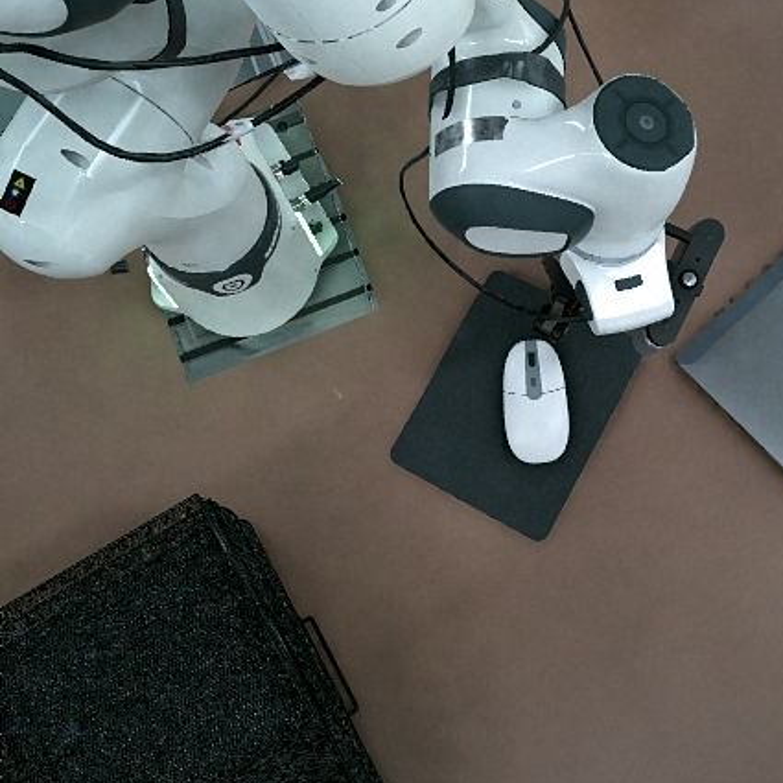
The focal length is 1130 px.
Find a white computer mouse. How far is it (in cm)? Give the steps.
Pixel: (540, 387)
Edge pixels: (531, 341), (539, 462)
Size in pixels = √((539 − 531)² + (462 − 341)²) = 121 px
Actual size ≈ 11.1 cm
Depth = focal length × actual size ÷ size in pixels = 1130 × 11.1 ÷ 121 = 103.7 cm
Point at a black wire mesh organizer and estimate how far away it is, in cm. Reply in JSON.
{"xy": [325, 708], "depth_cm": 88.4}
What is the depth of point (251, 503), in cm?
104.9
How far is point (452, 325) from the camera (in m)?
1.086
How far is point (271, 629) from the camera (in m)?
0.869
